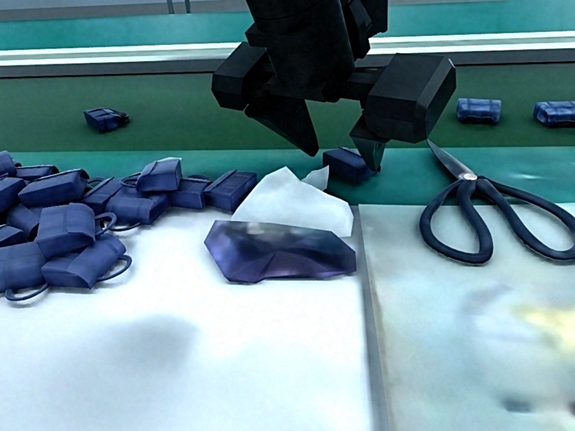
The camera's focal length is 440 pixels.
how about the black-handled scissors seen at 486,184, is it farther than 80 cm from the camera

No.

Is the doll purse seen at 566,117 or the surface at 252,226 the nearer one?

The surface at 252,226.

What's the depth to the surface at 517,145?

44.0 cm.

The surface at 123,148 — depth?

48.2 cm.

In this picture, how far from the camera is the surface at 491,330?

24.5 cm.

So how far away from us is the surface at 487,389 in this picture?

21.5 cm.

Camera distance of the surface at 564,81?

59.3 cm.

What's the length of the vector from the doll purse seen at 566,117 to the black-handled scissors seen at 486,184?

18.9 cm.

